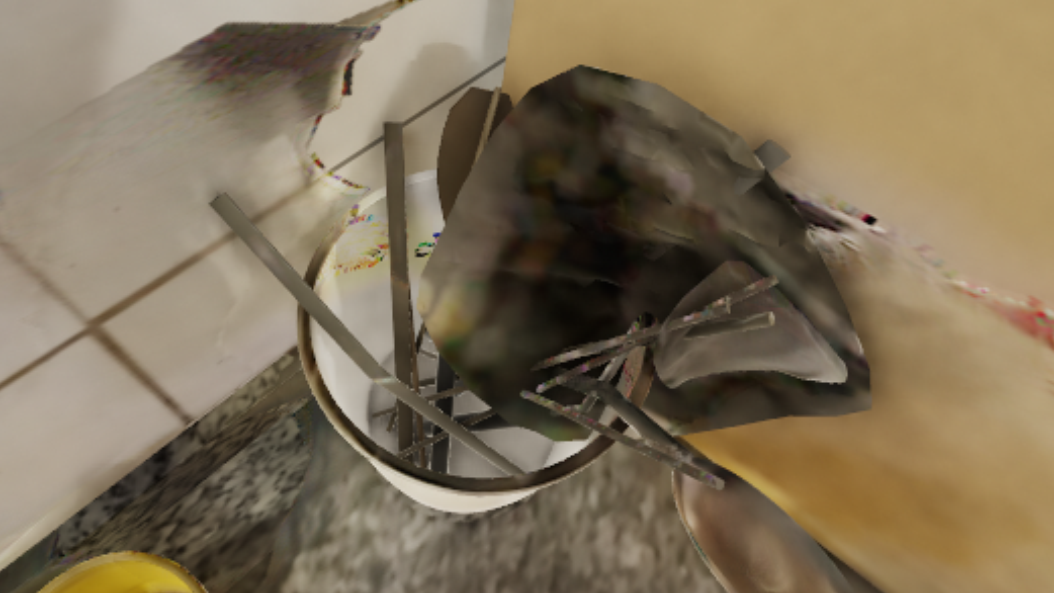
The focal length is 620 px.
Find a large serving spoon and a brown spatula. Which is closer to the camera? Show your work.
Large serving spoon: pixel (739, 557), depth ~ 23.4 cm
Brown spatula: pixel (458, 132), depth ~ 35.5 cm
Compare the depths: 23.4 < 35.5
Answer: large serving spoon
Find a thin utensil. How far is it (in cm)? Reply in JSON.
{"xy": [233, 213], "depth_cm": 28.5}
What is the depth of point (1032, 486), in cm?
28.4
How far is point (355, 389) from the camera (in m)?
0.436
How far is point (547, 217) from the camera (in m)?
0.305
